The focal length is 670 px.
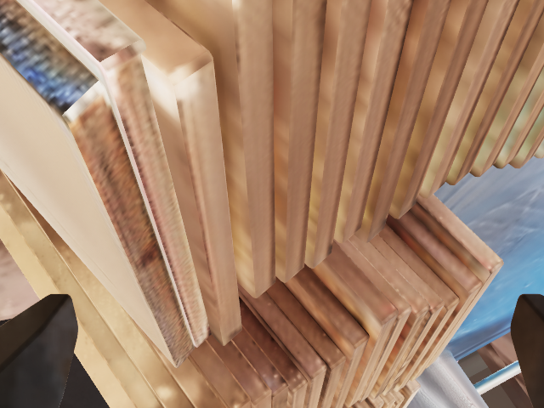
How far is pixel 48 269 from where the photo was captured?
0.808ft

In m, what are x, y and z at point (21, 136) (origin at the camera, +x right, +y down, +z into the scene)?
(-0.048, -0.013, 0.127)

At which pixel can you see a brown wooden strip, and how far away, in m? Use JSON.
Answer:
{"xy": [512, 39], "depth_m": 0.121}

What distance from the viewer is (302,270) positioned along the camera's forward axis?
23.2 centimetres

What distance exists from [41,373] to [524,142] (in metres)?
0.124

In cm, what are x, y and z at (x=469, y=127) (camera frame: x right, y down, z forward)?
(4.3, -1.7, 14.6)

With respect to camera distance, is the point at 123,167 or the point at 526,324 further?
the point at 526,324

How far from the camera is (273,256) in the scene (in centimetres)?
15.1

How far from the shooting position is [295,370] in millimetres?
232

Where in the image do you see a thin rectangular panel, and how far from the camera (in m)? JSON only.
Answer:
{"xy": [93, 178], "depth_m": 0.098}

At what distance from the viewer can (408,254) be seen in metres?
0.244

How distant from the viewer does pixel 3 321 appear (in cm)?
58.2

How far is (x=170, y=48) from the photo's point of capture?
8.8cm

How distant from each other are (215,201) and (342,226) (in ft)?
0.149

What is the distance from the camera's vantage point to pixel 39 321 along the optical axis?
0.381 ft

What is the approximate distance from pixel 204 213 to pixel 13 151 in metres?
0.063

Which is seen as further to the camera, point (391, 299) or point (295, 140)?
point (391, 299)

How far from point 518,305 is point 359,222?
0.043 metres

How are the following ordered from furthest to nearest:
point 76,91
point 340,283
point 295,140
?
1. point 340,283
2. point 295,140
3. point 76,91
